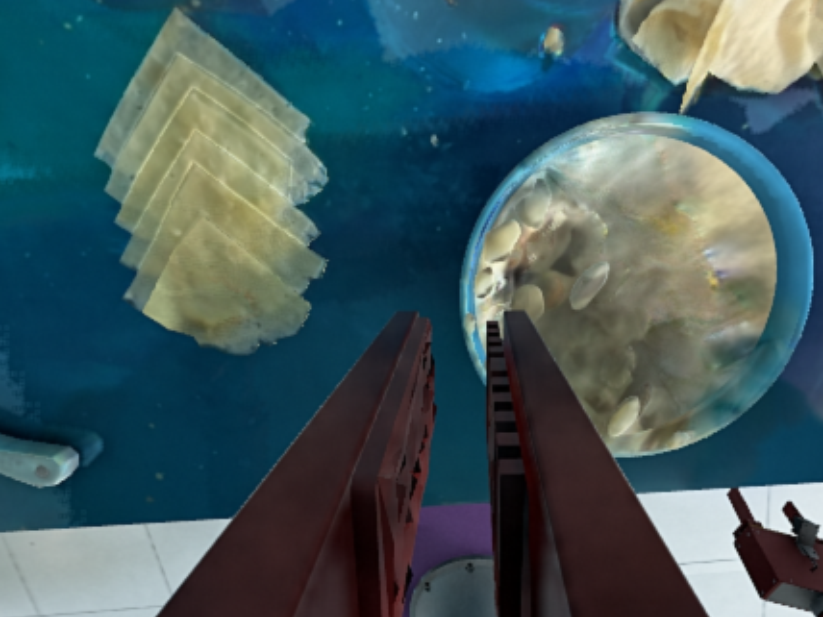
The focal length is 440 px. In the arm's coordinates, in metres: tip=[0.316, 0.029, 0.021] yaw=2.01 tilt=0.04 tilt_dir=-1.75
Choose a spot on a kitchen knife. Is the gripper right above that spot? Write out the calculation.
Kitchen knife: pixel (2, 458)
Spot straight below the gripper: (474, 282)
Gap right in the image ≈ -0.238 m
Gap up in the image ≈ -0.097 m
Image right, in the arm's axes = (cos(yaw), sin(yaw)) = (cos(2.01), sin(2.01)) = (-0.425, 0.905)
Image up, in the arm's axes = (-sin(yaw), cos(yaw)) = (-0.905, -0.425)
Move = gap right * image right + gap up * image up = -0.238 * (-0.425, 0.905) + (-0.097) * (-0.905, -0.425) = (0.189, -0.174) m
Goal = tip + move = (0.316, 0.029) + (0.189, -0.174) = (0.505, -0.145) m
Length of the move = sqrt(0.189^2 + (-0.174)^2) = 0.257 m
Lined up (within 0.02 m)? 0.257 >= 0.02, so no
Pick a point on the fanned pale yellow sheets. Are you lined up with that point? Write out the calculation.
Fanned pale yellow sheets: pixel (224, 308)
Spot straight below the gripper: (474, 282)
Gap right in the image ≈ -0.121 m
Gap up in the image ≈ -0.023 m
Image right, in the arm's axes = (cos(yaw), sin(yaw)) = (cos(2.01), sin(2.01)) = (-0.425, 0.905)
Image up, in the arm's axes = (-sin(yaw), cos(yaw)) = (-0.905, -0.425)
Move = gap right * image right + gap up * image up = -0.121 * (-0.425, 0.905) + (-0.023) * (-0.905, -0.425) = (0.072, -0.100) m
Goal = tip + move = (0.316, 0.029) + (0.072, -0.100) = (0.388, -0.071) m
Length of the move = sqrt(0.072^2 + (-0.100)^2) = 0.123 m
Lined up (within 0.02 m)? 0.123 >= 0.02, so no
